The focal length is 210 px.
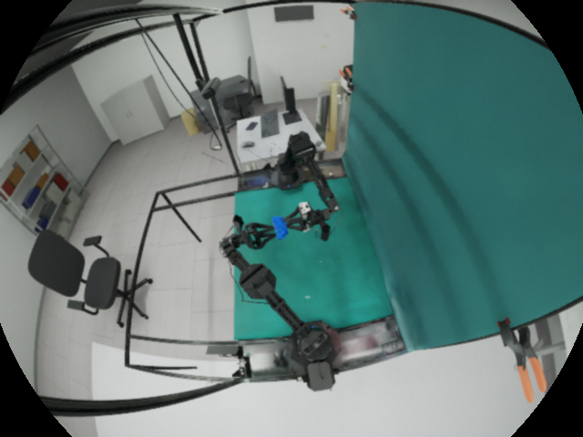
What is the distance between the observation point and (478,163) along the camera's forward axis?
33.1 cm

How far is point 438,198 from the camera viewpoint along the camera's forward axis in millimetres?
508

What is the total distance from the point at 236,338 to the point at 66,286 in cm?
165.4

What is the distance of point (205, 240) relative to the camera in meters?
1.991

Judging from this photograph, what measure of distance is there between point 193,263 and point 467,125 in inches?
83.40

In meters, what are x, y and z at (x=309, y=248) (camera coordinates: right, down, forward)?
(0.087, 0.150, 1.039)

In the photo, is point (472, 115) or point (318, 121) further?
point (318, 121)

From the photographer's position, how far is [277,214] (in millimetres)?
1179

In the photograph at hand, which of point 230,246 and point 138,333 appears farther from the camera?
point 138,333

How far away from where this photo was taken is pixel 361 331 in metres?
0.785

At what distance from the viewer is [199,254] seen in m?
1.906

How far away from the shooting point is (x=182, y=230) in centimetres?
208.7

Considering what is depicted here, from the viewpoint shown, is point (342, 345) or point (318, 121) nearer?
point (342, 345)

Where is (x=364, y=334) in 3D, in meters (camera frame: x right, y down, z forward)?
(0.311, 0.492, 0.775)

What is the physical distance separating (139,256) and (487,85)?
1.645 metres

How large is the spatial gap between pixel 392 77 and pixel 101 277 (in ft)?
7.696

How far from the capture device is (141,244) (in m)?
1.114
